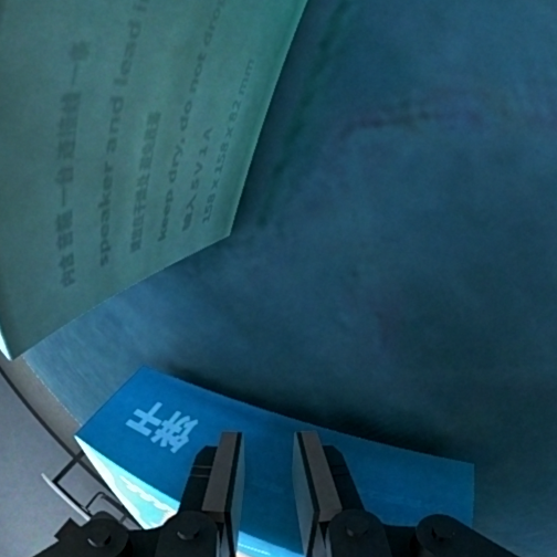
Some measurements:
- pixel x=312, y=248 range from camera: 99 mm
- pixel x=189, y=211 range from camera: 78 mm
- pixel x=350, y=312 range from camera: 103 mm
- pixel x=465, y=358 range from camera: 91 mm
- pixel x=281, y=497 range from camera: 83 mm
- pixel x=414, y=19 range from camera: 59 mm
